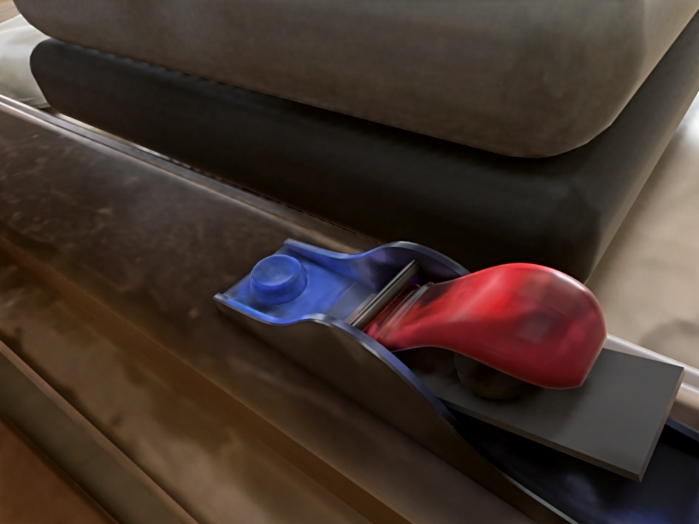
- the spot at pixel (341, 172) distance to camera (m): 0.262
- distance from camera to the spot at pixel (415, 152) (m): 0.241
- closer to camera (the spot at pixel (8, 500) vs the spot at pixel (400, 362)): spot at pixel (400, 362)
- est. distance the spot at pixel (23, 154) to the spot at pixel (8, 500) (m): 0.212
- nearer item, the spot at pixel (23, 154) vs the spot at pixel (513, 314): spot at pixel (513, 314)
- the spot at pixel (48, 210) camera depth (m): 0.274
